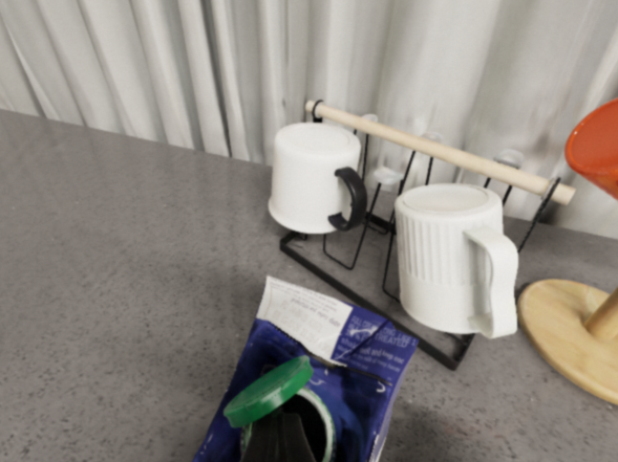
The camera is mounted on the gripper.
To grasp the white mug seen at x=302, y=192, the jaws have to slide right.
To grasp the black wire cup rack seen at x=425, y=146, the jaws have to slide right.
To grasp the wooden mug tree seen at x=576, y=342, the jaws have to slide right.
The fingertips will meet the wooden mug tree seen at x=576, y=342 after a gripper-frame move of 0.28 m right, 0.09 m down and 0.21 m forward.
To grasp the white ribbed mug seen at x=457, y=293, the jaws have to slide right.
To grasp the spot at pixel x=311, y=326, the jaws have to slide right.
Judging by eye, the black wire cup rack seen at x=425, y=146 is 0.30 m from the camera.
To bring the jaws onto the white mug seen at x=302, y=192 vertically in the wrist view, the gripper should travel 0.05 m up.
